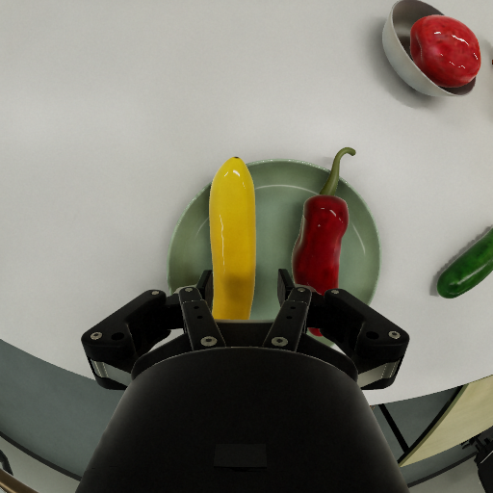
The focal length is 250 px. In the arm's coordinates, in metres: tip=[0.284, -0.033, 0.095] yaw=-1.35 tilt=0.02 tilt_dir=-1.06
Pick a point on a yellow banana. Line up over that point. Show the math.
Yellow banana: pixel (235, 246)
Spot straight below the gripper: (245, 274)
Error right in the image: about -0.008 m
Error up in the image: about 0.025 m
Image right, in the arm's axes = (cos(yaw), sin(yaw)) = (cos(-1.35), sin(-1.35)) = (0.219, -0.976)
Image up, in the arm's axes = (-sin(yaw), cos(yaw)) = (0.976, 0.219)
Move = error right * image right + error up * image up = -0.008 * (0.219, -0.976) + 0.025 * (0.976, 0.219) = (0.023, 0.013) m
Target = tip + move = (0.284, -0.033) + (0.023, 0.013) = (0.307, -0.020) m
Length of the move = sqrt(0.023^2 + 0.013^2) = 0.026 m
Lined up already (within 0.02 m)? 0.026 >= 0.02, so no
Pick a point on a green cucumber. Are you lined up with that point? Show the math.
Green cucumber: pixel (479, 267)
Spot straight below the gripper: (245, 274)
Error right in the image: about 0.275 m
Error up in the image: about -0.001 m
Image right, in the arm's axes = (cos(yaw), sin(yaw)) = (cos(-1.35), sin(-1.35)) = (0.219, -0.976)
Image up, in the arm's axes = (-sin(yaw), cos(yaw)) = (0.976, 0.219)
Move = error right * image right + error up * image up = 0.275 * (0.219, -0.976) + (-0.001) * (0.976, 0.219) = (0.059, -0.269) m
Target = tip + move = (0.284, -0.033) + (0.059, -0.269) = (0.343, -0.302) m
Length of the move = sqrt(0.059^2 + (-0.269)^2) = 0.275 m
Lined up (within 0.02 m)? 0.275 >= 0.02, so no
